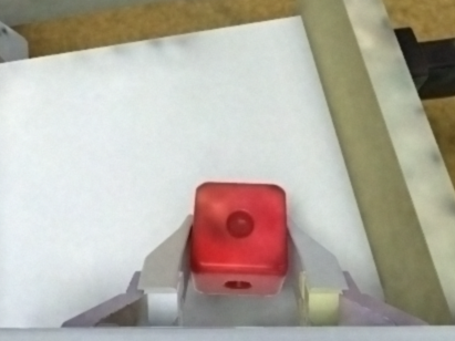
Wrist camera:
Would the red block at column 246, row 237 go between two walls 50 mm apart? Yes or no?
Answer: yes
